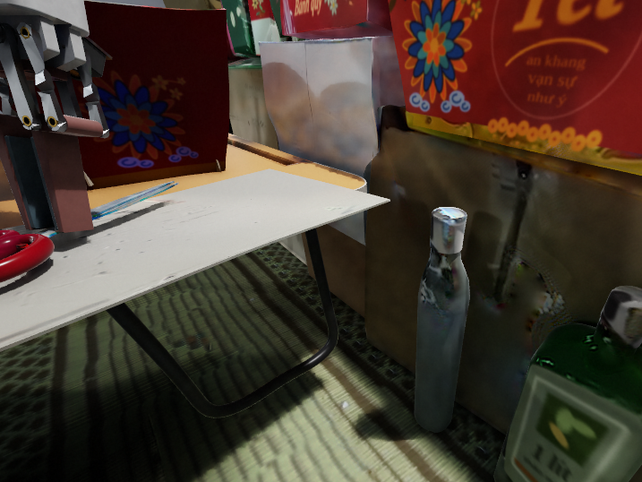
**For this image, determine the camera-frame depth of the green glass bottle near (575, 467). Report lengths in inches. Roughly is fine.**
Its depth is about 8 inches.

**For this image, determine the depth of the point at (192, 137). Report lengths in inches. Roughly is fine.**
Its depth is about 18 inches.

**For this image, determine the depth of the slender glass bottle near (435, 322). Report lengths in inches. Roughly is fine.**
Its depth is about 12 inches.

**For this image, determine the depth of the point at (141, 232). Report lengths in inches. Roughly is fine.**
Its depth is about 13 inches.

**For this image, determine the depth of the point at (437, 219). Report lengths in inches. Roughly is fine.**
Its depth is about 10 inches.

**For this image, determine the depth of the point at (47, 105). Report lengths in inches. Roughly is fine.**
Its depth is about 11 inches.

